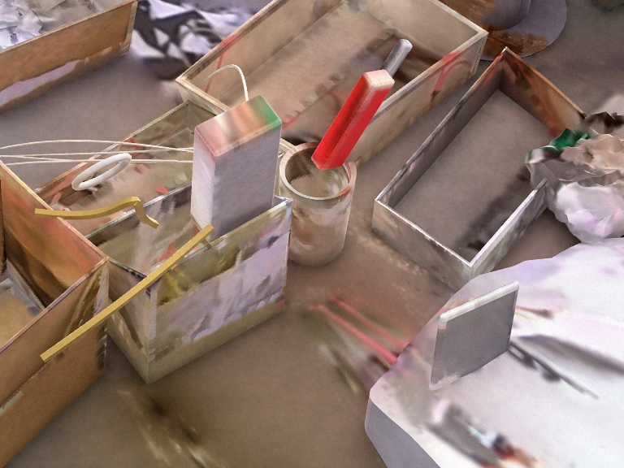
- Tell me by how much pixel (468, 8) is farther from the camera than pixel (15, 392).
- 0.38 meters
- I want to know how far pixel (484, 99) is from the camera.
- 1.75 meters
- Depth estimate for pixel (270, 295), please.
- 1.56 meters
